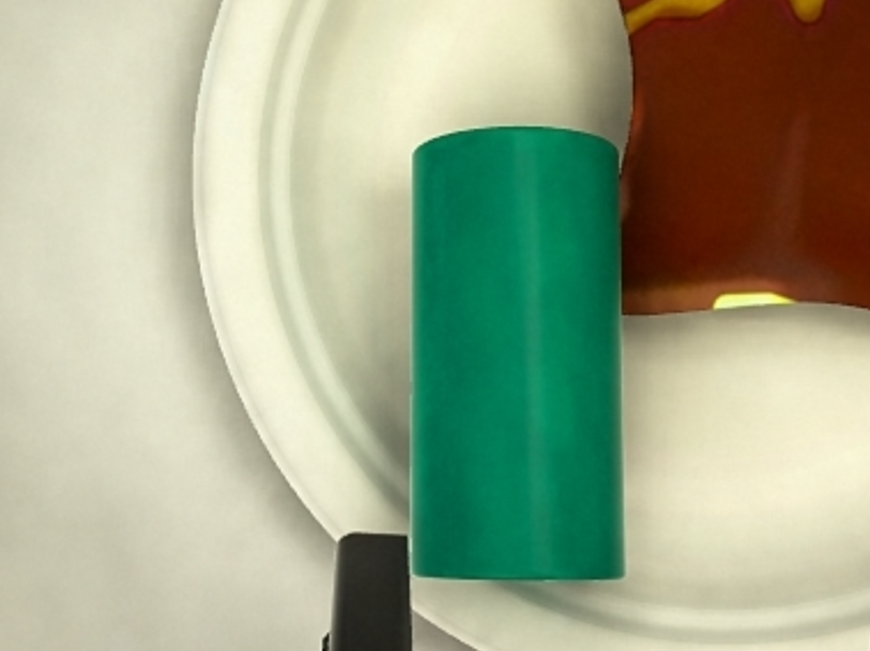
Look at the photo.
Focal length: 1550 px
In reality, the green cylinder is 1.1 in wide.
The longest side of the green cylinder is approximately 2.3 in.
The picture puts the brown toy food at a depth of 8.4 in.
